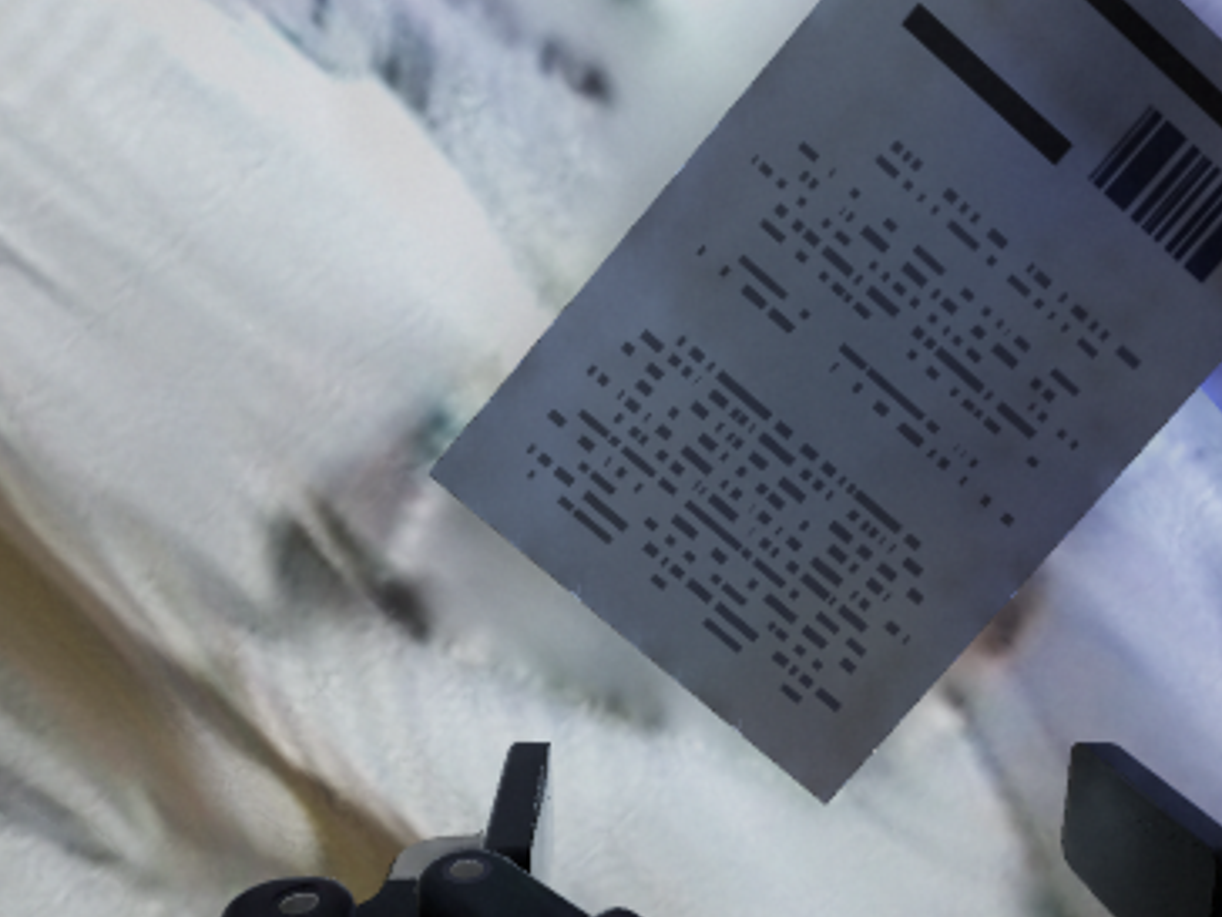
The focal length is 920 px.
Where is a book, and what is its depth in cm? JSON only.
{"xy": [924, 136], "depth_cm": 21.4}
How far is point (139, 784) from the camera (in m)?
0.274
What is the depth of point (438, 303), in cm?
23.2
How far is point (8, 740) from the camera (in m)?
0.265
